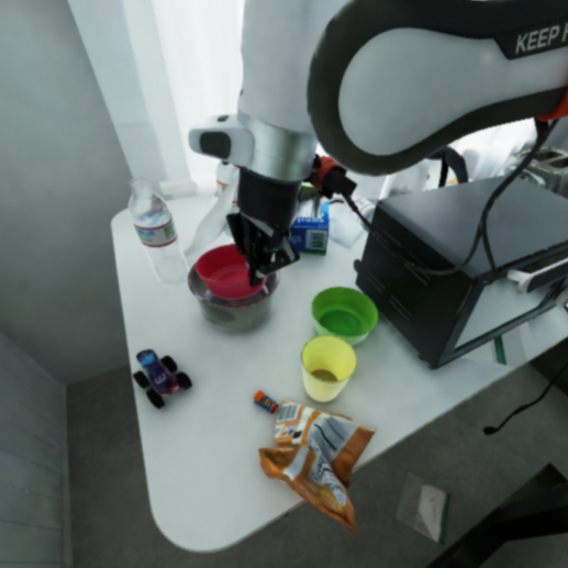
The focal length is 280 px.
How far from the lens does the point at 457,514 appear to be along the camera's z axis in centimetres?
85.5

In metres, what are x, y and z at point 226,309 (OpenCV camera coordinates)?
(-0.086, 0.042, 0.452)

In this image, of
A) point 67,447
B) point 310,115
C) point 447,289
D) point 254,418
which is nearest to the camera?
point 310,115

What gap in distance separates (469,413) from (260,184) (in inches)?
52.55

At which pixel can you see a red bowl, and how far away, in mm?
(225,271), 539 mm

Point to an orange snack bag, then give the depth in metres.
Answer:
(318, 477), 0.298 metres

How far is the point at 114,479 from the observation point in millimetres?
962

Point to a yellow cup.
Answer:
(335,368)

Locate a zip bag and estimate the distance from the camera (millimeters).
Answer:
(431,515), 854 millimeters

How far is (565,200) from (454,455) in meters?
0.98

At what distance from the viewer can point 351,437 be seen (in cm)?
33.5

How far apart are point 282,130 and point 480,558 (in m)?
1.19

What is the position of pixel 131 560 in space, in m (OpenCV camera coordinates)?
(-0.447, 0.820, 0.804)

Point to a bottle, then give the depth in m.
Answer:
(143, 204), 0.475 m

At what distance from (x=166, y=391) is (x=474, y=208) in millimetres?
547

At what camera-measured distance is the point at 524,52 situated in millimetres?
160

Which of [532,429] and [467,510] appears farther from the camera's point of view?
[532,429]

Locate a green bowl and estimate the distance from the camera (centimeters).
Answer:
[337,310], 55.0 centimeters

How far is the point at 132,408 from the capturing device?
1.15 m

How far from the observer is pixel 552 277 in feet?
1.09

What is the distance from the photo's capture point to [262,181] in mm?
321

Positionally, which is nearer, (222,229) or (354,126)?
(354,126)

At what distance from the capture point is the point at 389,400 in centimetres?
41.3
